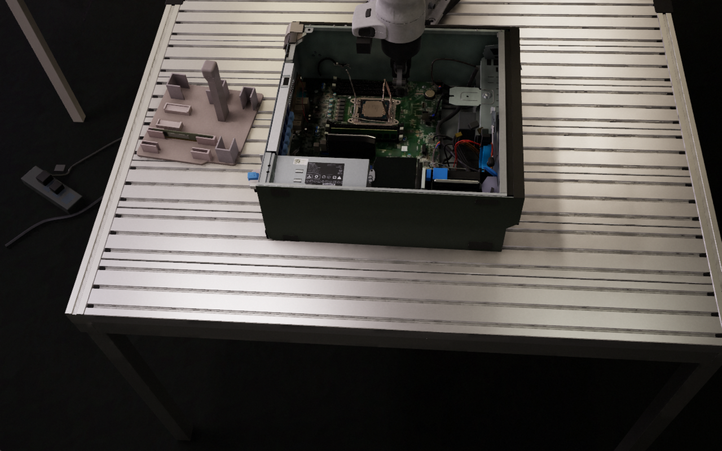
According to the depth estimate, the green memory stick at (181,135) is 1.55 m from the camera.
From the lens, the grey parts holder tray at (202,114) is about 1.60 m away.
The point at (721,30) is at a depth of 2.76 m.
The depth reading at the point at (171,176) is 1.52 m.
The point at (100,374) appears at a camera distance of 2.13 m.
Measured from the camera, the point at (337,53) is 1.56 m away.
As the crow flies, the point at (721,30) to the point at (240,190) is 2.13 m.
